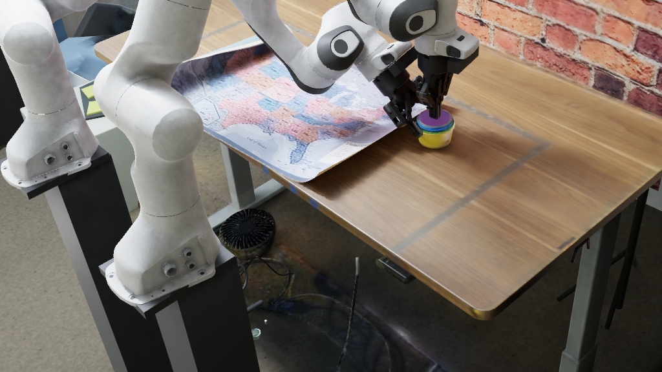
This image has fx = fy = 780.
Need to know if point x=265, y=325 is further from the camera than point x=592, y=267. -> Yep
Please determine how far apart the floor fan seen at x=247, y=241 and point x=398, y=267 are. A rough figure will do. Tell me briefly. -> Close to 1.3 m.
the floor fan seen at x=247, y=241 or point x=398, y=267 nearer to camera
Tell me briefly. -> Point x=398, y=267, it seems.
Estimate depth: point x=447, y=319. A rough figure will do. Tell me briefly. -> It's about 2.5 m away.
